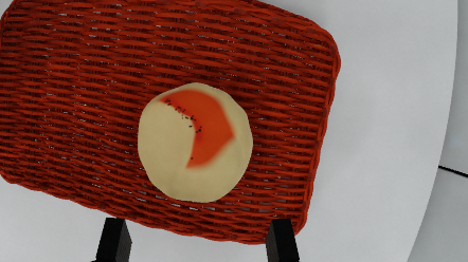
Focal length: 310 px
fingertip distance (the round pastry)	4.5cm
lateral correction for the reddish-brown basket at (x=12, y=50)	left
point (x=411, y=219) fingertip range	29.7cm
